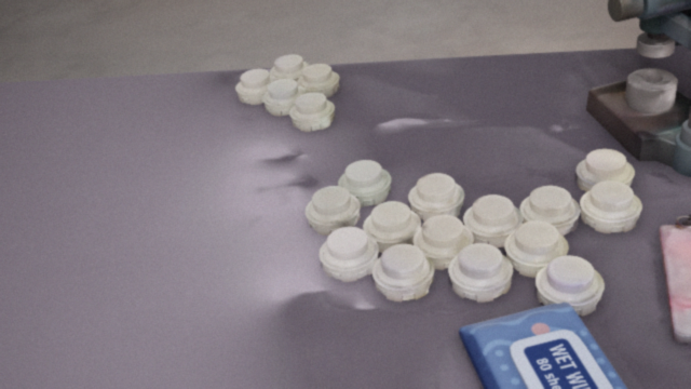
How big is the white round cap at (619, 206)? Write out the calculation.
Physical span: about 6.5 cm
Endpoints: (580, 206), (642, 206)
Apparent span = 642 - 580 = 62 px
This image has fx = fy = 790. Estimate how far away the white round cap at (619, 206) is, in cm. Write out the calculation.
Depth = focal length * physical span / apparent span = 790 * 6.5 / 62 = 82.8 cm
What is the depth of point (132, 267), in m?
0.914
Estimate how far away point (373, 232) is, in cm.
88.2
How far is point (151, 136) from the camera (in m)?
1.160
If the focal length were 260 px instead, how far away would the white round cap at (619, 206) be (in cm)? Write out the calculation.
Depth = focal length * physical span / apparent span = 260 * 6.5 / 62 = 27.3 cm
